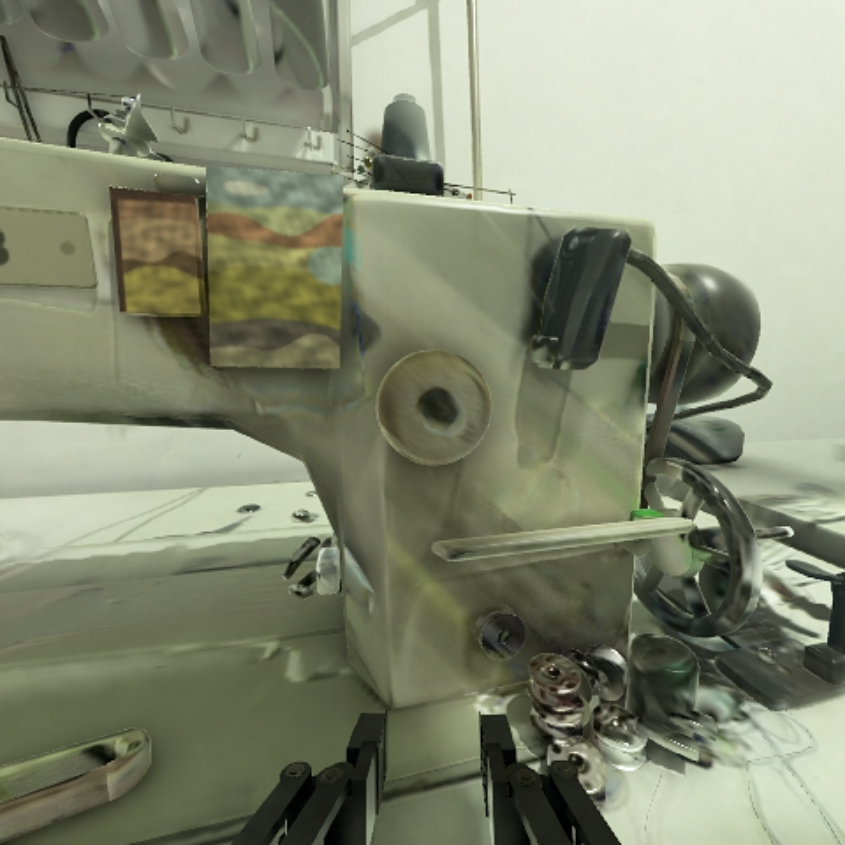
Input: open gripper how much for the stitch dial @ (449,391) (centimeters)? A rough figure will do.
Output: 4
Input: Tell me how wide the metal bobbin @ (544,669) is. Measure in centimeters. A rough figure will do.
Output: 2
Input: Could you estimate how far the metal bobbin @ (544,669) is from the camera (centimeters)? A rough figure will do.
Output: 16
Input: What's the distance from my viewpoint to the stitch dial @ (449,391) (centimeters)? A rough figure will do.
Output: 14
